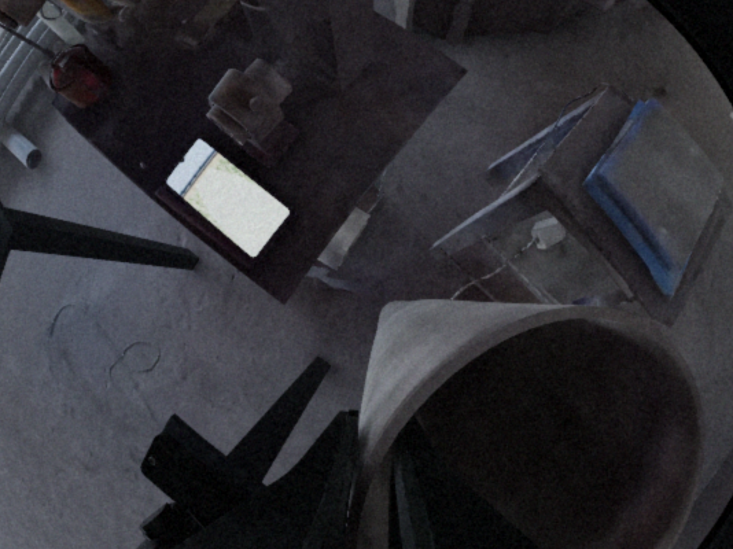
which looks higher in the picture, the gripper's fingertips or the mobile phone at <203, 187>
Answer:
The mobile phone at <203, 187>.
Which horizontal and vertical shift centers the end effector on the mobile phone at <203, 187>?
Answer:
216 mm to the left; 36 mm up.
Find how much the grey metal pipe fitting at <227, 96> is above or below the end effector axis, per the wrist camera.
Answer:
125 mm up.
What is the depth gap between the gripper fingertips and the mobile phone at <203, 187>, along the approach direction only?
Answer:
Approx. 320 mm.
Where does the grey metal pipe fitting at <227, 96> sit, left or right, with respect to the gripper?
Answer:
Left.
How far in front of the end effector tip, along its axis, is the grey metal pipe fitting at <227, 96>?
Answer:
Approx. 239 mm.
